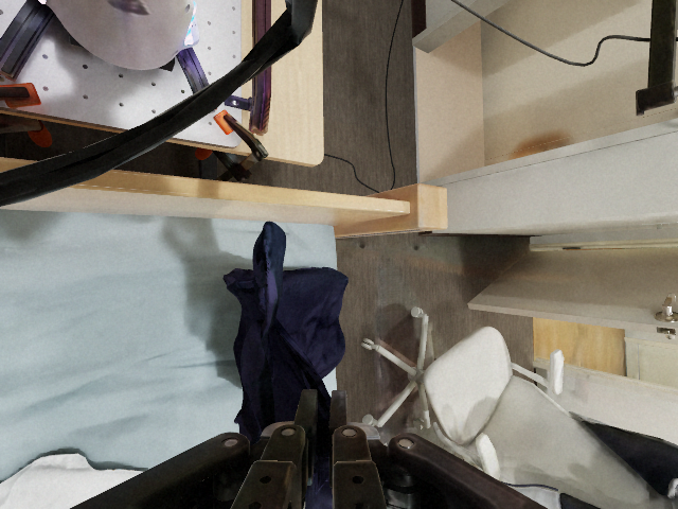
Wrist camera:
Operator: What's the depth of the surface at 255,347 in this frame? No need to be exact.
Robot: Around 15 cm.
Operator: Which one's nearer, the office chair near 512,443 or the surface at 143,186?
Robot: The surface at 143,186, by the look of it.
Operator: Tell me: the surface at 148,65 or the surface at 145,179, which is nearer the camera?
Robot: the surface at 145,179
